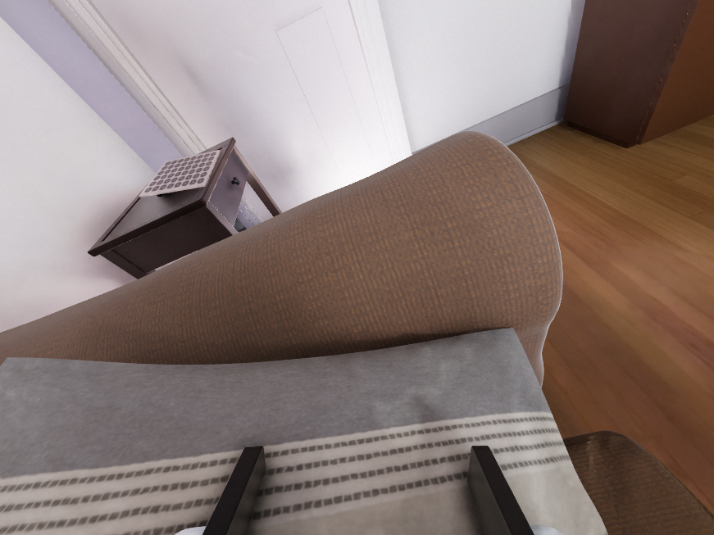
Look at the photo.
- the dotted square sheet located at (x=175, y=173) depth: 95.4 centimetres
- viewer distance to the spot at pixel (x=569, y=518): 11.4 centimetres
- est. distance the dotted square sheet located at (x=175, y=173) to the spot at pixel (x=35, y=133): 37.0 centimetres
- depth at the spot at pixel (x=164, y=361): 22.7 centimetres
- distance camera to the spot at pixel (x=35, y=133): 83.0 centimetres
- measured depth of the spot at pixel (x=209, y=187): 83.0 centimetres
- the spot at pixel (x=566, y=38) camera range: 116.7 centimetres
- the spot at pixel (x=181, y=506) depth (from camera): 10.1 centimetres
